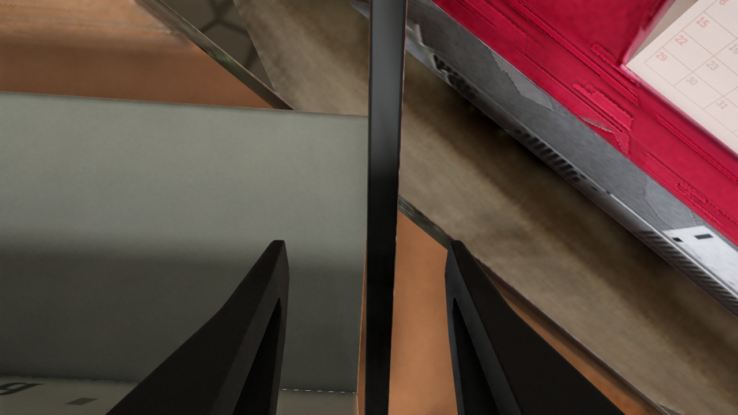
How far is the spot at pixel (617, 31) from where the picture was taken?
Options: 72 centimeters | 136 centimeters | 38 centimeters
38 centimeters
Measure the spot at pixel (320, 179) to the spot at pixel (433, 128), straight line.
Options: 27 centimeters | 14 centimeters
27 centimeters
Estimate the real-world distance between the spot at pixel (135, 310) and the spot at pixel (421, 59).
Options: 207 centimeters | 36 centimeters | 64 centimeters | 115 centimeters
36 centimeters
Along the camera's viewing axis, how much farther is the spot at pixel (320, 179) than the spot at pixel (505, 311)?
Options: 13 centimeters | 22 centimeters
22 centimeters
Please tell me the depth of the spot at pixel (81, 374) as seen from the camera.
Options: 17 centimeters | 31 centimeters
31 centimeters
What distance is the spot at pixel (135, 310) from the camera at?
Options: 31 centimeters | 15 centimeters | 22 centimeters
31 centimeters
